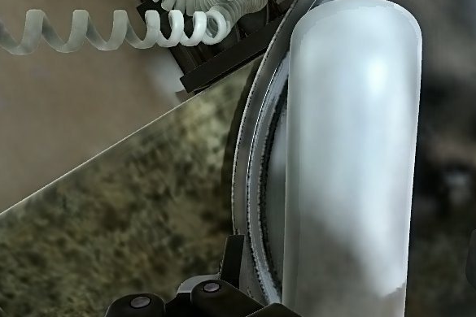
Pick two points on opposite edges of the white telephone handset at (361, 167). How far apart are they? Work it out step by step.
Real size ≈ 5.1 cm
Opposite edges: (285, 163), (414, 170)
Size in pixels = sqrt((414 - 285)^2 + (170 - 163)^2) = 129 px
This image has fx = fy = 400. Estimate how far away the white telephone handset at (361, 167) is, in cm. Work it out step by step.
Depth = focal length * real size / size in pixels = 400 * 5.1 / 129 = 15.8 cm
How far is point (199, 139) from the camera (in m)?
0.201
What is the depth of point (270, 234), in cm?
21.0
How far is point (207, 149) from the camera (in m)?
0.203
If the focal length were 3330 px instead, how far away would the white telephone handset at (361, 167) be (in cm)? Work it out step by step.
Depth = focal length * real size / size in pixels = 3330 * 5.1 / 129 = 131.7 cm
